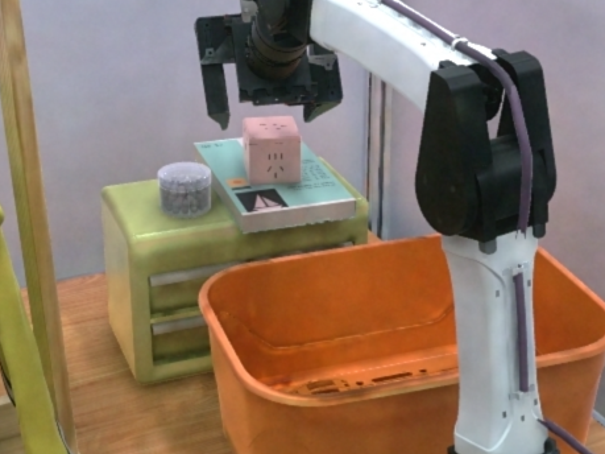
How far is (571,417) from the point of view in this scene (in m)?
1.142

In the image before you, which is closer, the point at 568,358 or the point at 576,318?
the point at 568,358

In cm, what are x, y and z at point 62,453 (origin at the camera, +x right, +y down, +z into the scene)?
(-20.7, 19.5, 102.7)

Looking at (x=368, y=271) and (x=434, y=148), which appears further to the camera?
(x=368, y=271)

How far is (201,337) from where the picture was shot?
4.470 feet

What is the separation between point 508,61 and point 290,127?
49.4 cm

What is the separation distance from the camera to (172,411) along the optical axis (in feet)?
4.304

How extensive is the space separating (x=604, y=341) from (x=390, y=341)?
0.296 meters

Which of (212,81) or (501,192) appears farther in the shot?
(212,81)

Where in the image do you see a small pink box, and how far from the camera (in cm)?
(273, 162), 133.0 cm

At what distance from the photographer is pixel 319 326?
1313mm

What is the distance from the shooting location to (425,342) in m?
1.362

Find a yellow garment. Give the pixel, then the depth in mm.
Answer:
(24, 379), 962 mm

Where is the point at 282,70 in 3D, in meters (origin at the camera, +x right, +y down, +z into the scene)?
(-0.019, -0.153, 1.150)

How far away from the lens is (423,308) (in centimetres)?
134.8

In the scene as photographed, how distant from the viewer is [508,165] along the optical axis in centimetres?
88.5

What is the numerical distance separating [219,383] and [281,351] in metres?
0.119

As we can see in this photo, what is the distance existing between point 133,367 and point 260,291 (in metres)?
0.191

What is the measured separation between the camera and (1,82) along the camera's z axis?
3.279 feet
